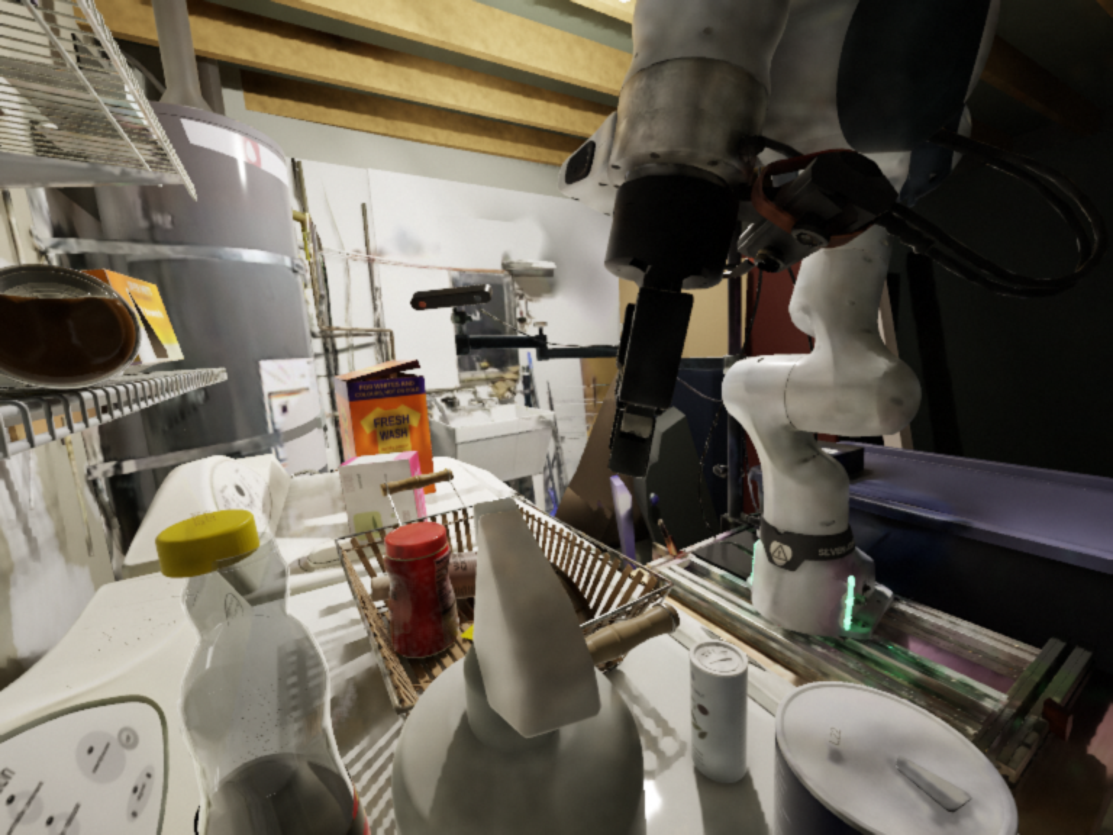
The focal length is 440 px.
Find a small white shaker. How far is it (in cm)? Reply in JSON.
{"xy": [720, 673], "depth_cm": 31.1}
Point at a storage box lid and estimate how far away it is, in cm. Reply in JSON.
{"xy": [1026, 493], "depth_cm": 77.8}
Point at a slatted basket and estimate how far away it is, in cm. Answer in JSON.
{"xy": [629, 634], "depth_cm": 29.5}
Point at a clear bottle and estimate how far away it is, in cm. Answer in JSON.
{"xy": [284, 727], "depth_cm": 20.8}
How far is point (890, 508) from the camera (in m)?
0.740
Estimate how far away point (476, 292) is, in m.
0.901
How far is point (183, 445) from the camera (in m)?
1.194
